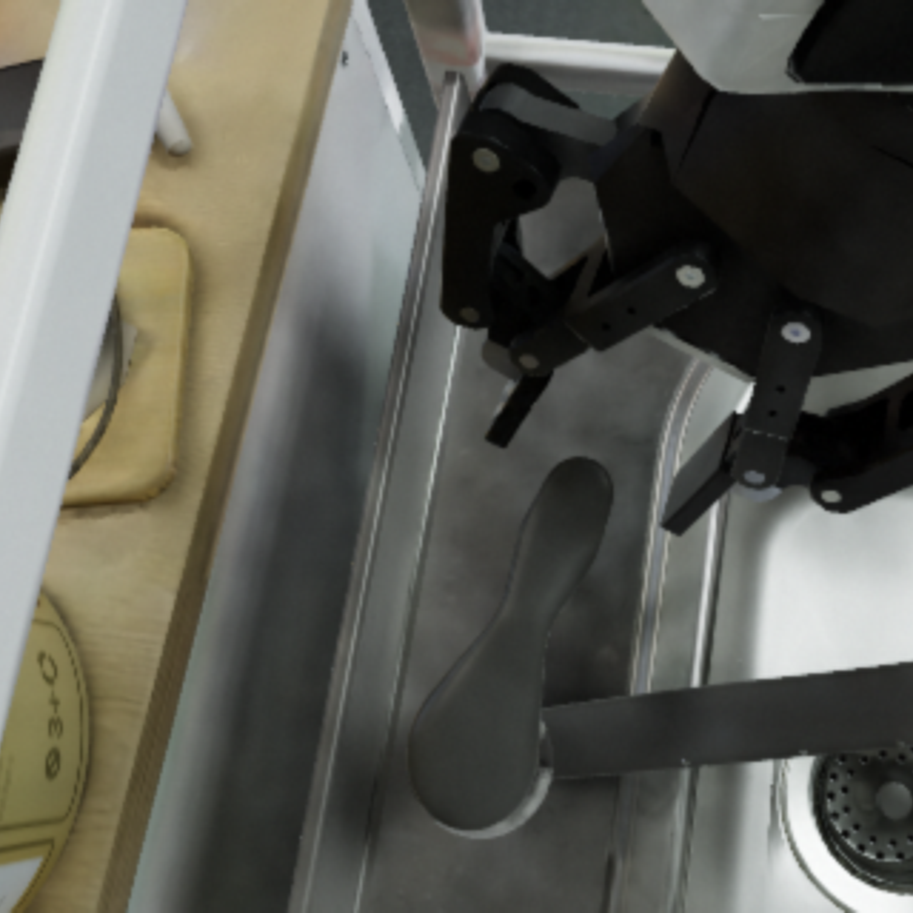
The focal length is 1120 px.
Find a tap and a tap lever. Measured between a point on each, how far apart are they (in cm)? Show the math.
Tap: pixel (517, 820), depth ≈ 33.4 cm
Tap lever: pixel (480, 754), depth ≈ 32.3 cm
Difference across the image ≈ 2.5 cm
Depth difference = 33.4 - 32.3 = 1.1 cm
Straight-line distance = √(difference across the image² + depth difference²) = √(2.5² + 1.1²) = 2.7 cm
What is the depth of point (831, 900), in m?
0.547
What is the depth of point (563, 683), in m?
0.432
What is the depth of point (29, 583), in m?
0.168
